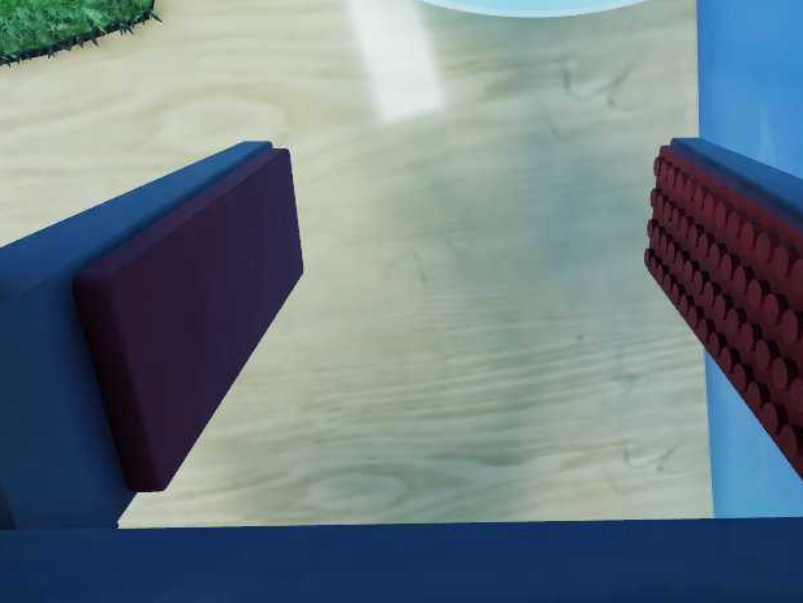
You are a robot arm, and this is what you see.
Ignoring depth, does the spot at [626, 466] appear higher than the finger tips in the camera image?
No.
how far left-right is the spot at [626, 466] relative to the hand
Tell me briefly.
0.090 m right or so.
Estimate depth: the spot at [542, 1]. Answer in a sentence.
Its depth is about 0.175 m.
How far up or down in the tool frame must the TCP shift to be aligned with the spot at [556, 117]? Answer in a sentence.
In the gripper's frame, the vertical correction needed to align with the spot at [556, 117] is 0.012 m down.
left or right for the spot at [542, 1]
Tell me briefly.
My answer: right.
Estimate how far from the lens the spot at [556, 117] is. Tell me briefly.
About 0.290 m from the camera.
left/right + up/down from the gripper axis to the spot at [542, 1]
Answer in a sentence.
It's 0.020 m right and 0.034 m up in the gripper's frame.
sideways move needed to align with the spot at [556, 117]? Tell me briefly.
0.041 m right, more or less.
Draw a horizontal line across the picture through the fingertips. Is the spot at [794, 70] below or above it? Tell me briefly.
The spot at [794, 70] appears above the fingertips in the picture.
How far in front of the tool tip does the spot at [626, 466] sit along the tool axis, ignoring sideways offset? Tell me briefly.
0.188 m more.
